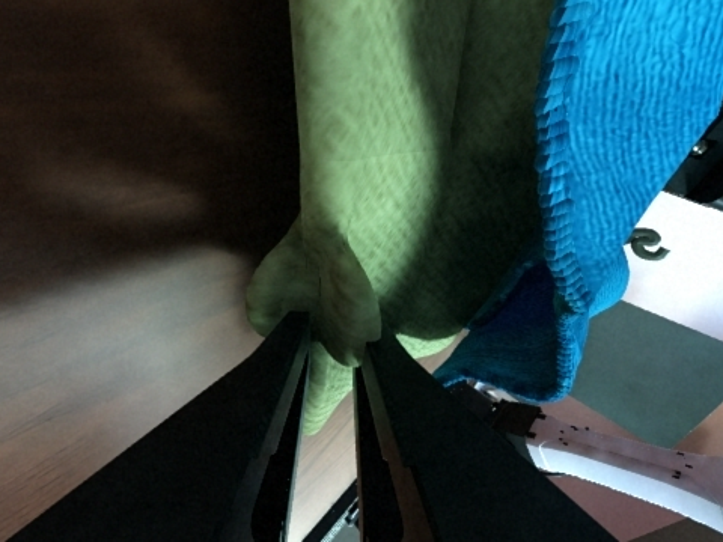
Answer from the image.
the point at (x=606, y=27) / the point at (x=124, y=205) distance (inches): 3.9
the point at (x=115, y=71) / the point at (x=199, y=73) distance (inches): 0.7
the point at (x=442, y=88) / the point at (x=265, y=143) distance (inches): 2.1
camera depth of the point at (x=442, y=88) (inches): 3.2
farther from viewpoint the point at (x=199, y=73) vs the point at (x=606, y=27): point at (x=199, y=73)
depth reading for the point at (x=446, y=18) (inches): 2.9
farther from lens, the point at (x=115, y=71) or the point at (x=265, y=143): point at (x=265, y=143)
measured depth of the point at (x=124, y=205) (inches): 2.8
